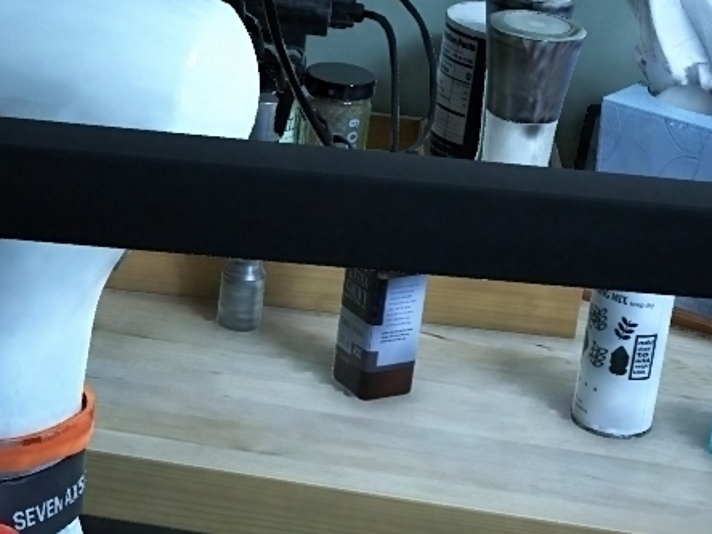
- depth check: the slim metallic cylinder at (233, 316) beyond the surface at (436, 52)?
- No
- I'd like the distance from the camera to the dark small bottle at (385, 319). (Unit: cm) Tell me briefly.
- It's roughly 153cm from the lens.
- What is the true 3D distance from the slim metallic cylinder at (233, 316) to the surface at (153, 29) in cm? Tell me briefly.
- Best guess: 50cm.
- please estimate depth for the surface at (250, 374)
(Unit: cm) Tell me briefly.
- Roughly 156cm from the viewpoint.
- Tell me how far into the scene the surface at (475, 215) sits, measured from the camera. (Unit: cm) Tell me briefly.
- I'd say 56cm.
